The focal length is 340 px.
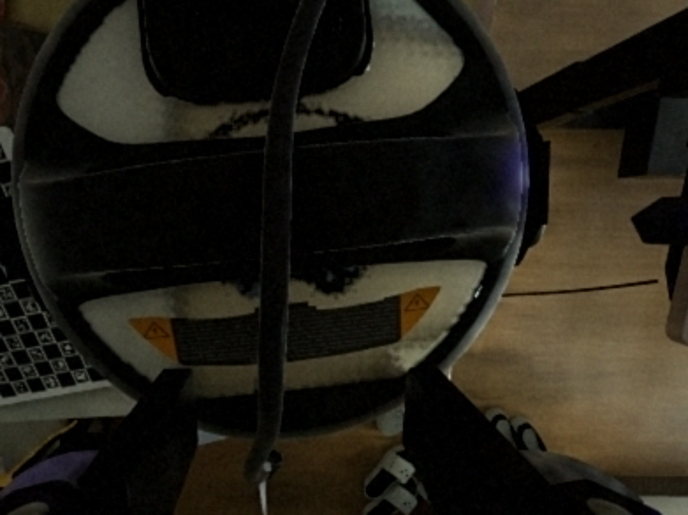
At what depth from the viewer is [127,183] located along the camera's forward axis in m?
0.092

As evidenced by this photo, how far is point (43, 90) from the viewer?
0.410 ft

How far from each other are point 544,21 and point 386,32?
142.5 centimetres

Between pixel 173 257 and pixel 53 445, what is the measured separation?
4.242 ft

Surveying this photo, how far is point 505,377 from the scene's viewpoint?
1.410 m

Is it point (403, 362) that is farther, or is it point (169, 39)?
point (403, 362)

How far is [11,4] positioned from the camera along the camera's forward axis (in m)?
0.327

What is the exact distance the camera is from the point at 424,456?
0.237ft

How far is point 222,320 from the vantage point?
0.485ft

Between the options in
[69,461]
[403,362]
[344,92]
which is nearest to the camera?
[69,461]

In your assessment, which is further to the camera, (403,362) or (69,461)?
(403,362)

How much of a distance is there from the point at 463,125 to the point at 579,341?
156.8cm

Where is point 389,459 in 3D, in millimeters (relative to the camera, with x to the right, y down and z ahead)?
(143, 779, 1304)

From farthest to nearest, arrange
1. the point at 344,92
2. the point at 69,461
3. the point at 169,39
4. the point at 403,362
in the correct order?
1. the point at 403,362
2. the point at 344,92
3. the point at 169,39
4. the point at 69,461

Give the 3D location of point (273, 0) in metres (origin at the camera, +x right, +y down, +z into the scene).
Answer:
(-0.029, -0.093, 0.130)

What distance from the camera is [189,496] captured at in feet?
3.920

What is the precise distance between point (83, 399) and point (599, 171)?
1.615 meters

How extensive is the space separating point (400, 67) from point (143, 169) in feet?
0.375

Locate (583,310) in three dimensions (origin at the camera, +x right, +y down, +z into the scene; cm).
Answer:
(83.4, 20.9, 144.0)

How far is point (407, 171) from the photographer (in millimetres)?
109

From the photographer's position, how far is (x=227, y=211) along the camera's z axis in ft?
0.313

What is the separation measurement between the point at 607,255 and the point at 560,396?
553 millimetres
